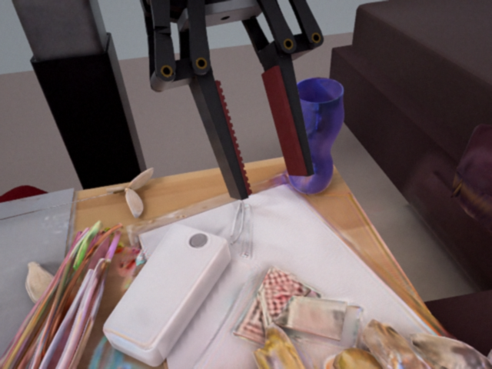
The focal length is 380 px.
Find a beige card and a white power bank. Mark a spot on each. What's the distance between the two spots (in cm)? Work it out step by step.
Beige card: pixel (305, 310), depth ≈ 36.5 cm
White power bank: pixel (134, 317), depth ≈ 34.5 cm
Offset in the image plane ≈ 15.9 cm
Depth offset = 36.5 − 34.5 = 2.0 cm
Straight-line distance = √(offset in the image plane² + depth offset²) = √(15.9² + 2.0²) = 16.0 cm
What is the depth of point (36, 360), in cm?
30.6
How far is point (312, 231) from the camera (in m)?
0.455
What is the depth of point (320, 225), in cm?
46.1
